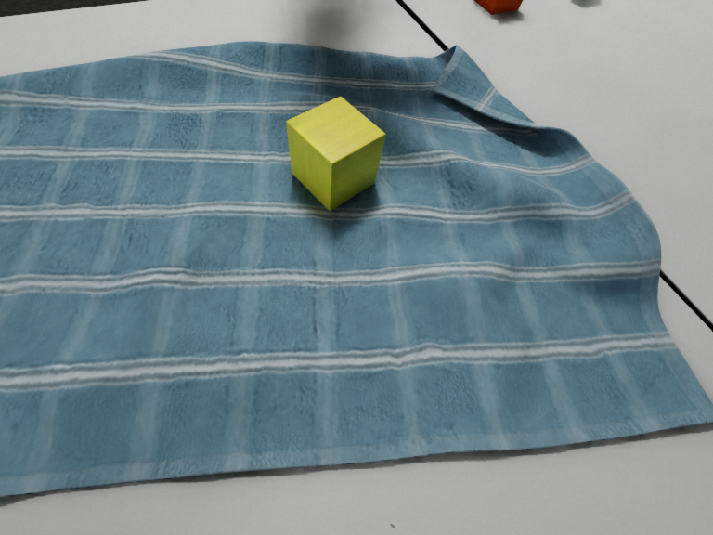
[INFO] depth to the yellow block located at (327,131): 0.21 m
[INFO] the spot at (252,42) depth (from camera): 0.31 m
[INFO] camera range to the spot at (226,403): 0.17 m
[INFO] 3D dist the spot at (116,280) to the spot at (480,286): 0.24 m
